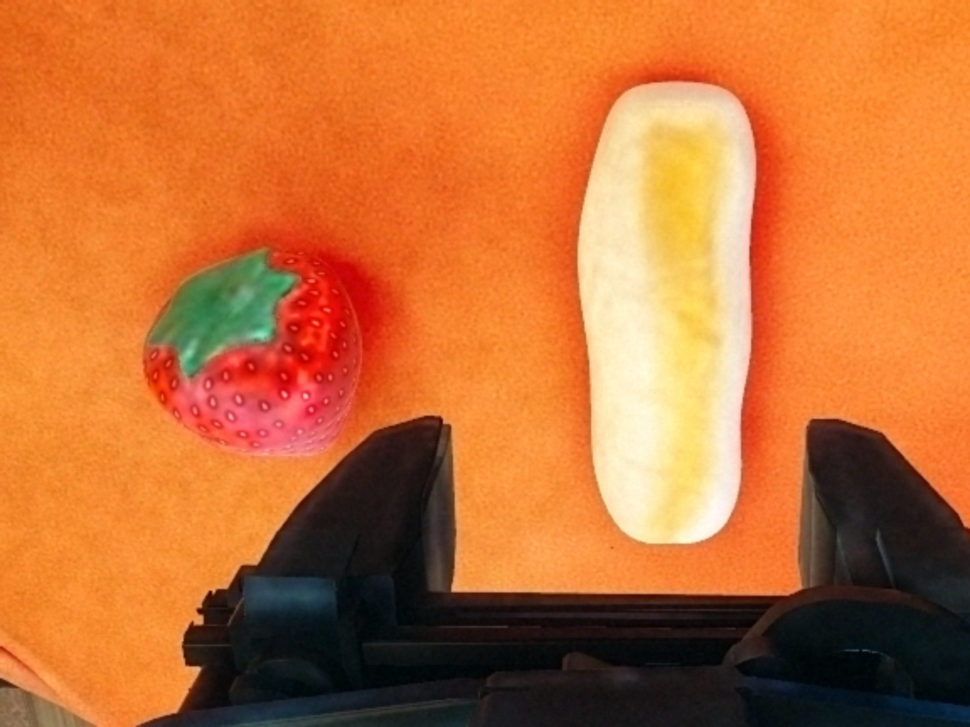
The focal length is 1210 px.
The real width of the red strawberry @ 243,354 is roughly 0.04 meters.
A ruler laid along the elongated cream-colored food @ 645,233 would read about 0.09 meters.
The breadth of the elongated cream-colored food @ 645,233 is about 0.03 meters.
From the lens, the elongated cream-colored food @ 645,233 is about 0.22 meters away.
